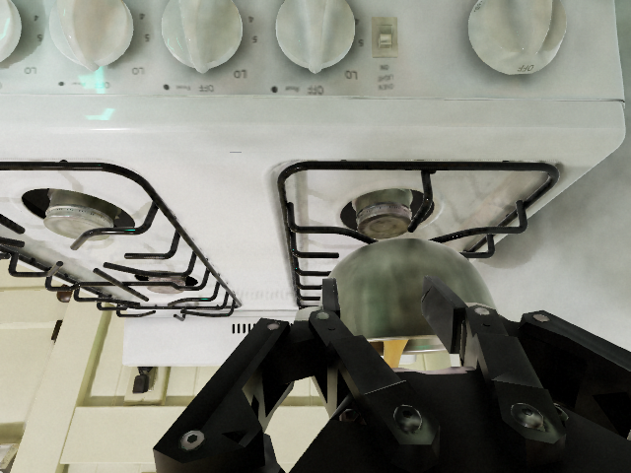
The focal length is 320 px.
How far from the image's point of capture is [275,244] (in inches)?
14.37

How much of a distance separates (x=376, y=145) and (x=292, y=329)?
14.9 cm

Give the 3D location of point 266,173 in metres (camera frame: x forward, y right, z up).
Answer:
(0.245, -0.038, 0.049)

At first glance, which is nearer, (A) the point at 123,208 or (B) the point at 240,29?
(B) the point at 240,29

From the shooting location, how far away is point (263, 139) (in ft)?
0.70

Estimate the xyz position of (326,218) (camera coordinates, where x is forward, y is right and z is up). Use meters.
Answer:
(0.361, 0.013, 0.021)

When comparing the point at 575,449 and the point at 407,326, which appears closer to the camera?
the point at 575,449

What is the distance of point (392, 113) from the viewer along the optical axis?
8.33 inches

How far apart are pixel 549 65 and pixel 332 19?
15.3cm

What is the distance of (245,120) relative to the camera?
208mm

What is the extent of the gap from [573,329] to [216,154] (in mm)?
216

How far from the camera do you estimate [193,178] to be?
24.9 centimetres

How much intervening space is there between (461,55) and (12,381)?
1158 millimetres

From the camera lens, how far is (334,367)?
0.10 m

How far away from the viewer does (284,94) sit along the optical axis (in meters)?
0.21

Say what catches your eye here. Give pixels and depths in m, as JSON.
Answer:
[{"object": "knob", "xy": [314, 28], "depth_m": 0.182}, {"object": "burner grate", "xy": [553, 170], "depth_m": 0.243}]

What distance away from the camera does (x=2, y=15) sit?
195 mm
